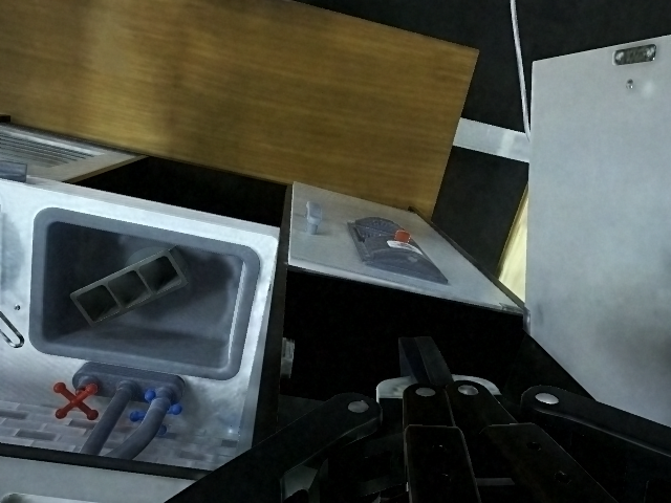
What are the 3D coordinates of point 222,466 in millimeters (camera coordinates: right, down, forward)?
(-23, 43, 92)

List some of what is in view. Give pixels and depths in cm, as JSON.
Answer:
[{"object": "toy kitchen cabinet door", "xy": [347, 240], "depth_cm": 61.0}, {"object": "red tap handle", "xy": [61, 415], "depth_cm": 52.0}, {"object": "faucet", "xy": [158, 406], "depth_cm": 46.7}, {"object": "ice tray", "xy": [111, 290], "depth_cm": 56.1}]

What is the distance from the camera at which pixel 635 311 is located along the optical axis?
12.70 inches

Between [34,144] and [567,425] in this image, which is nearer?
[567,425]

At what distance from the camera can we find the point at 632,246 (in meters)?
0.318

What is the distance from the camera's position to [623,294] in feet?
1.096

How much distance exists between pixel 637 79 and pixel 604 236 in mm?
113

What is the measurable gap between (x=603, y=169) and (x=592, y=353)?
0.152m

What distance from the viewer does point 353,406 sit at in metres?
0.114

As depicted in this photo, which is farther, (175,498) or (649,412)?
(649,412)

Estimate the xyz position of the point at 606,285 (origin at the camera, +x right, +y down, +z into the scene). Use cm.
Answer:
(20.8, 2.6, 35.2)

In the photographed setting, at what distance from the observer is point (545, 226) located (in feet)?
1.421

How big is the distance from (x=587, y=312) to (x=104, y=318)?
1.751 ft

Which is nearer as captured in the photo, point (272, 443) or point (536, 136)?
point (272, 443)

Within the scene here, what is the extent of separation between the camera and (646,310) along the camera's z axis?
0.312 metres

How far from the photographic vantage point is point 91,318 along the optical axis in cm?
57.2

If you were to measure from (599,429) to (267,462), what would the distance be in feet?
0.242

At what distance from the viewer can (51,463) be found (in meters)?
0.365
